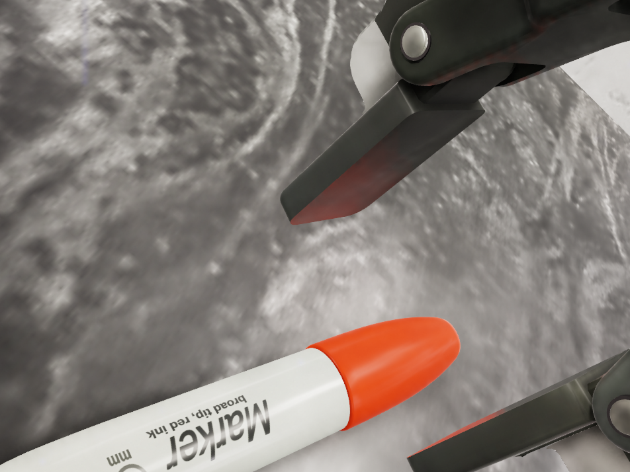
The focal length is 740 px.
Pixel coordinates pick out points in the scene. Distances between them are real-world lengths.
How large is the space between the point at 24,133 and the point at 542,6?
131 mm

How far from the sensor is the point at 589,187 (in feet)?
1.138

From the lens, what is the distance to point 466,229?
0.884 ft

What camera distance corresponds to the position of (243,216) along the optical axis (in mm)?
208

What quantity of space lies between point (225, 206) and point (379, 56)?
92 mm

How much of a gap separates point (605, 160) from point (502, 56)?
291 millimetres

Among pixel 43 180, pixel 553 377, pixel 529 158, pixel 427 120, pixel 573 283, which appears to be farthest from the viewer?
pixel 529 158

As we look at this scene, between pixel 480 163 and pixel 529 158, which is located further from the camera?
pixel 529 158

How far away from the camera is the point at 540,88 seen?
0.373 meters

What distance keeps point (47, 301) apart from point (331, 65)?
0.151 meters

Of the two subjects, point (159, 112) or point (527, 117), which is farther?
point (527, 117)

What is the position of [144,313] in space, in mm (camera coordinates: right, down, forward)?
(-40, 18, 173)

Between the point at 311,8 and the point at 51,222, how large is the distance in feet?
0.503

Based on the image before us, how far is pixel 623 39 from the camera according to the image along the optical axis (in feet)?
0.375

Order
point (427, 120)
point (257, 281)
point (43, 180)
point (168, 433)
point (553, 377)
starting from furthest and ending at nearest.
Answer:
point (553, 377), point (257, 281), point (43, 180), point (168, 433), point (427, 120)

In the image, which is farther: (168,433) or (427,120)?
(168,433)

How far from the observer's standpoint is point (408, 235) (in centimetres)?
24.7

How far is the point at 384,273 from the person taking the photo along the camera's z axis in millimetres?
230

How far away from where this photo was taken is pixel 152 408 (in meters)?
0.149

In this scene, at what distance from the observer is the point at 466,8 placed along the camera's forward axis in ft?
0.346

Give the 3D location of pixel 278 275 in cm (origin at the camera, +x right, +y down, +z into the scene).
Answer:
(-1.0, 1.1, 20.4)

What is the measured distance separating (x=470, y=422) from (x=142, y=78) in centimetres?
13.8

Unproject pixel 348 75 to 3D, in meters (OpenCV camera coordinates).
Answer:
(0.012, -0.060, 0.276)
